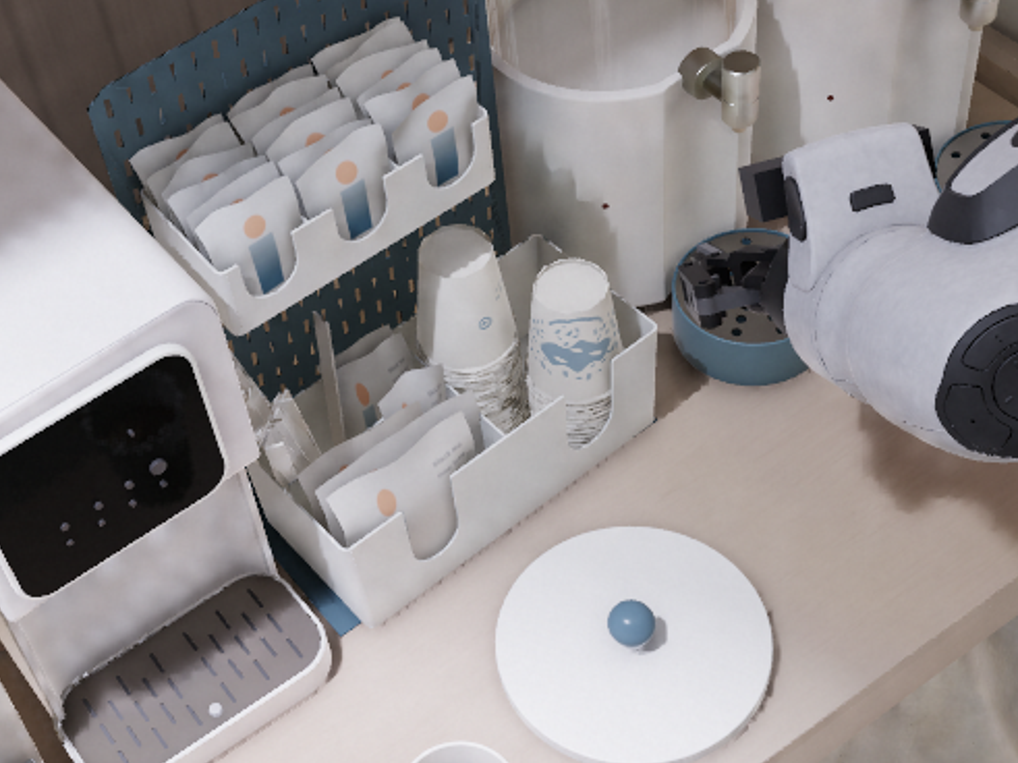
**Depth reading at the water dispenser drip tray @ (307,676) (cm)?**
119.3 cm

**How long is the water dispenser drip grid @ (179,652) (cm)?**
17.9 cm

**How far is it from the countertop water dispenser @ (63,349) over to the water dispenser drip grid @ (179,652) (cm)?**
32.4 cm

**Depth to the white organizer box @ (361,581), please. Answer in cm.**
118.8 cm

